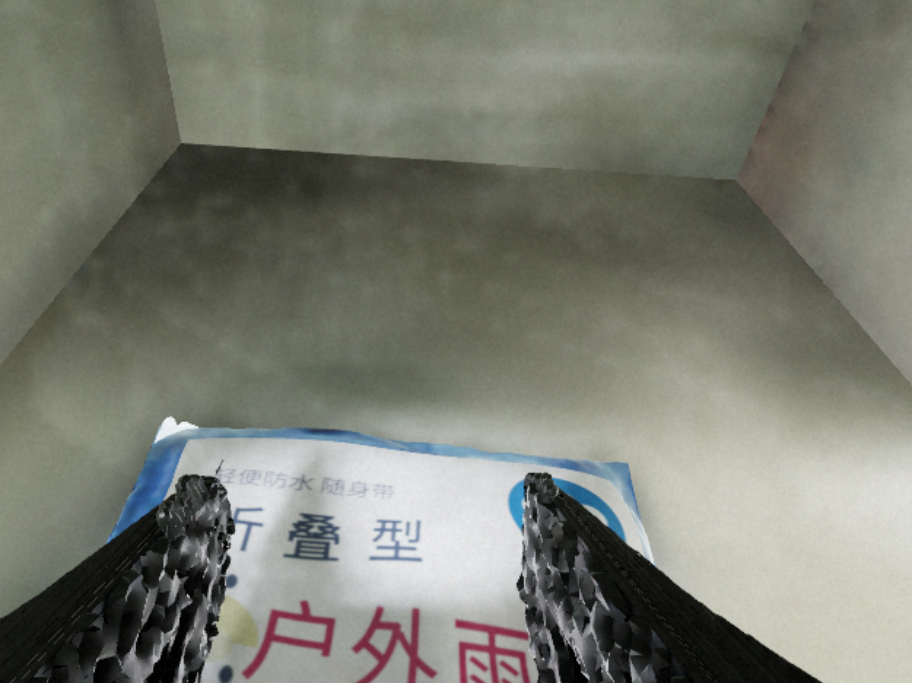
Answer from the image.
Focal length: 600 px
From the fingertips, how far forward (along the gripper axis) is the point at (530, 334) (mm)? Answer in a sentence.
The along-axis distance from the fingertips to the point at (530, 334) works out to 111 mm.
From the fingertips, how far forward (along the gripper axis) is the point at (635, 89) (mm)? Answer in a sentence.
The along-axis distance from the fingertips to the point at (635, 89) works out to 231 mm.
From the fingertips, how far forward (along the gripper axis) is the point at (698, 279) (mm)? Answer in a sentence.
The along-axis distance from the fingertips to the point at (698, 279) works out to 147 mm.
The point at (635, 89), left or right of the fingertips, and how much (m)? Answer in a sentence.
The lateral offset of the point at (635, 89) from the gripper fingertips is 0.120 m to the right.
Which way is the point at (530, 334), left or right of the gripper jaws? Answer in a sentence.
To line up with the point at (530, 334), the gripper must shift right.
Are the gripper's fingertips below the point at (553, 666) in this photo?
No.
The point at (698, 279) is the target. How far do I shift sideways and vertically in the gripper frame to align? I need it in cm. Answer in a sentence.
Aligning the claw with the point at (698, 279) in the gripper's own frame takes 12.5 cm to the right and 2.6 cm down.
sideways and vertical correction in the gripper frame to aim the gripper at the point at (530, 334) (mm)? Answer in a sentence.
The sideways and vertical offset from the gripper's axis to the point at (530, 334) is 51 mm to the right and 30 mm down.
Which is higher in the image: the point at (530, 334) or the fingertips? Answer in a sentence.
In the image, the point at (530, 334) appears higher than the fingertips.
